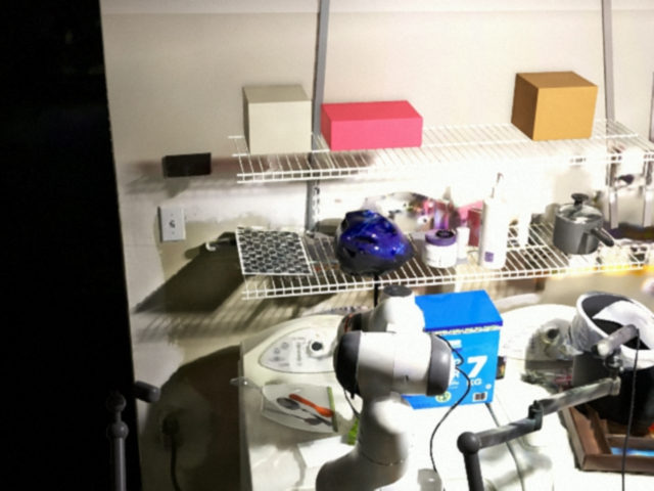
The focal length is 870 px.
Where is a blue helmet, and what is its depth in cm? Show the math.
Location: (371, 236)
Opposite edges: (345, 213), (387, 274)
Span in pixels = sqrt((387 - 345)^2 + (274 - 213)^2) = 74 px
True span ≈ 22.4 cm
Distance from the camera = focal length * true span / span in pixels = 870 * 22.4 / 74 = 263.4 cm
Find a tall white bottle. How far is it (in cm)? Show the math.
Location: (497, 214)
Opposite edges: (490, 269), (500, 171)
Span in pixels = sqrt((500 - 490)^2 + (269 - 171)^2) = 99 px
True span ≈ 29.2 cm
Distance from the camera = focal length * true span / span in pixels = 870 * 29.2 / 99 = 256.6 cm
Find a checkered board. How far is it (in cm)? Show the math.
Location: (251, 244)
Opposite edges: (239, 252), (305, 251)
Span in pixels = sqrt((305 - 239)^2 + (252 - 251)^2) = 66 px
True span ≈ 19.5 cm
Distance from the camera = focal length * true span / span in pixels = 870 * 19.5 / 66 = 257.0 cm
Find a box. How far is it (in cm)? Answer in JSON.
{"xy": [285, 106], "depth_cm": 232.0}
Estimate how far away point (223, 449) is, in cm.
300.5
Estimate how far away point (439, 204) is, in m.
2.68
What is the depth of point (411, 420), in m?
1.54
